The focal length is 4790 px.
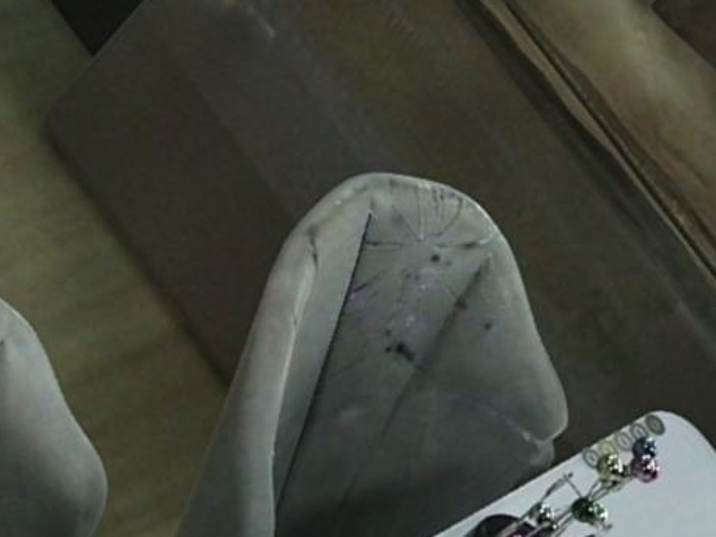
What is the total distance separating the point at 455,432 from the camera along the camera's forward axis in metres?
4.52

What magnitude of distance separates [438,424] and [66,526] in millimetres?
526

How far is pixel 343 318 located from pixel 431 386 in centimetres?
15.3

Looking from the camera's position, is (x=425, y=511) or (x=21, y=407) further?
(x=425, y=511)

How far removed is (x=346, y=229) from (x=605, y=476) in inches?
12.89

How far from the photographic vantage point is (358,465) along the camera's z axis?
14.813 feet

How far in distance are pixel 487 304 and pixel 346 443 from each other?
0.19 m

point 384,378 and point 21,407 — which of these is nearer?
point 21,407

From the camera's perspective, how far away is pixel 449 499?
4.56m

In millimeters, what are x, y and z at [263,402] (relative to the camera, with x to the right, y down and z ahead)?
(-83, 117, 4199)

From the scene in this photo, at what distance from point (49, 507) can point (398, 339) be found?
475mm

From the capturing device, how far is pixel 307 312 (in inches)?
168.87

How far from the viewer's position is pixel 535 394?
4486 mm

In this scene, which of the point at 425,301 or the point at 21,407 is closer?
the point at 21,407

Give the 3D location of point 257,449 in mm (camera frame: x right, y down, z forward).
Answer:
(-88, 159, 4196)

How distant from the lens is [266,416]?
420.2cm

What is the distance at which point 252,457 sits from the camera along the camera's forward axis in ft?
13.76

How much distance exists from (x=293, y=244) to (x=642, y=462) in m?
0.36

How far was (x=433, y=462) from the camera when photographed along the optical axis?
454.2cm

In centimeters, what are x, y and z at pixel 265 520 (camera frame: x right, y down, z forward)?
(-8.1, 22.1, 419.5)

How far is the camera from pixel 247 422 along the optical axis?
165.19 inches
